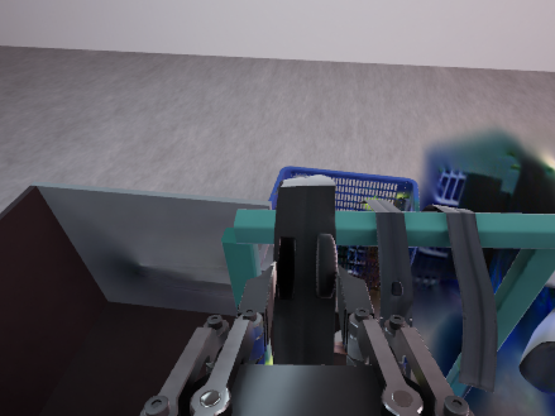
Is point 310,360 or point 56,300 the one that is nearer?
point 310,360

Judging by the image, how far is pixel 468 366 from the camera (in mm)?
318

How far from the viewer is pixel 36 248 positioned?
98.2 centimetres

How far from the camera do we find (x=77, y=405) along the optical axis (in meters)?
1.040

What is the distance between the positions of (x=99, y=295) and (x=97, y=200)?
42.9 cm

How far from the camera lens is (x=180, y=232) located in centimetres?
98.8

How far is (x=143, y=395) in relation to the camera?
1.047 m

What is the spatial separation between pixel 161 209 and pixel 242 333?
33.93 inches

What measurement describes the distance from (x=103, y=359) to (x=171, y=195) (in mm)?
588

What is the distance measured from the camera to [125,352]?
1.148 metres

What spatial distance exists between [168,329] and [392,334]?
1180 millimetres

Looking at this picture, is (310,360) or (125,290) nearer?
(310,360)

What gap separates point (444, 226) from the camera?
38.6cm

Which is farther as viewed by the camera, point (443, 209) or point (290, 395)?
point (443, 209)

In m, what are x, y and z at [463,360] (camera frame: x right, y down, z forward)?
(0.167, 0.138, 0.320)

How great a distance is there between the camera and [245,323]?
13.2 centimetres

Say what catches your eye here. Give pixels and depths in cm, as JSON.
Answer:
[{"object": "long black strip", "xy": [477, 297], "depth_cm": 34.1}]

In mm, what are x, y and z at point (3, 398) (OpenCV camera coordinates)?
(-640, 451, 917)
